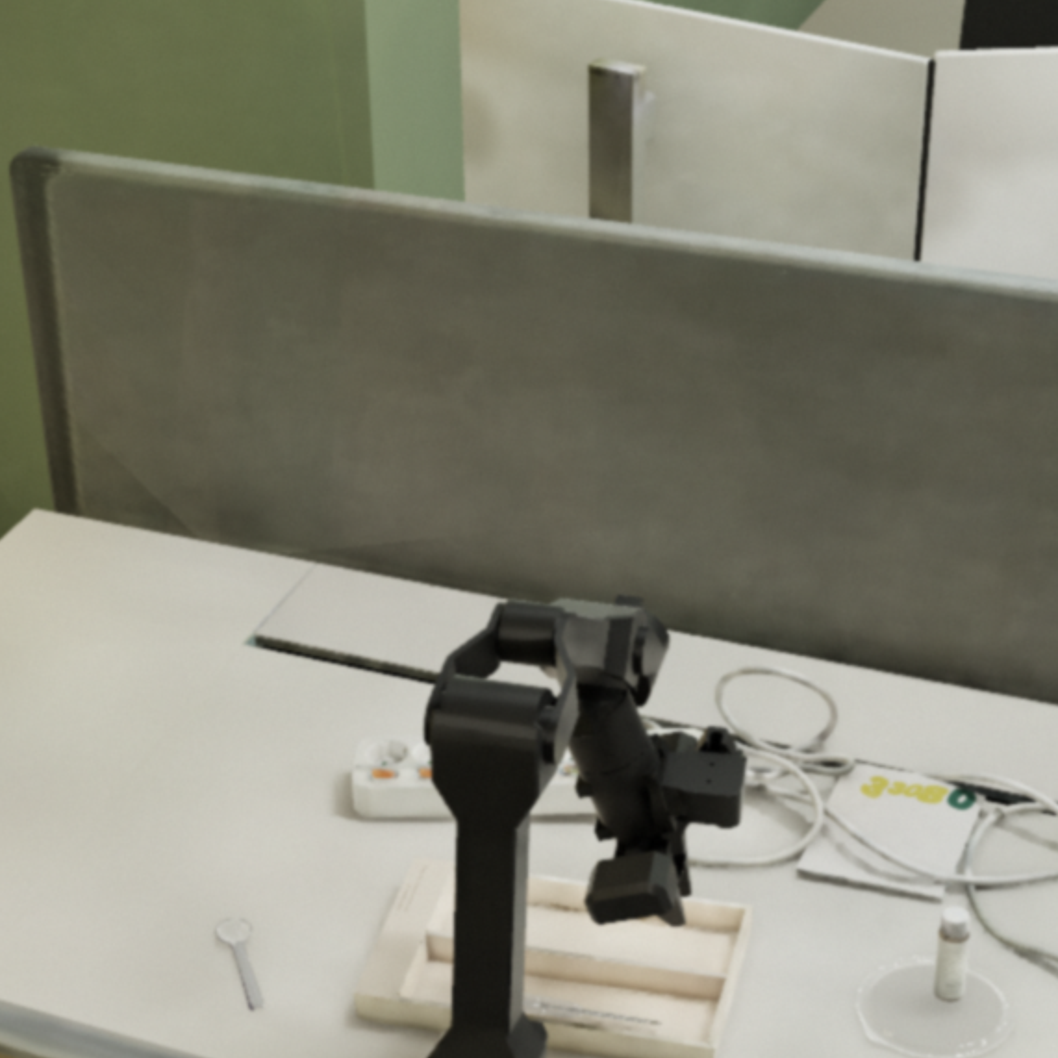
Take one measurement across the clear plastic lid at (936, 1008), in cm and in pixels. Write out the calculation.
Physical span ≈ 12.0 cm
Edges: (858, 992), (1013, 1024)
Apparent span = √((1013 - 858)² + (1024 - 992)²) = 158 px
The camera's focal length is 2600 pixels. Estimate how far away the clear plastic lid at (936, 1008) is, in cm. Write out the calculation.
Distance = focal length · physical span / apparent span = 2600 · 12.0 / 158 = 197.5 cm
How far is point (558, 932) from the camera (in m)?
2.125
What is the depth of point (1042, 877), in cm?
214.4
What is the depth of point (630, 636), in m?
1.782
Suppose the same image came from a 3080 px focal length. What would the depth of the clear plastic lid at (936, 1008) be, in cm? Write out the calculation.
Distance = focal length · physical span / apparent span = 3080 · 12.0 / 158 = 233.9 cm
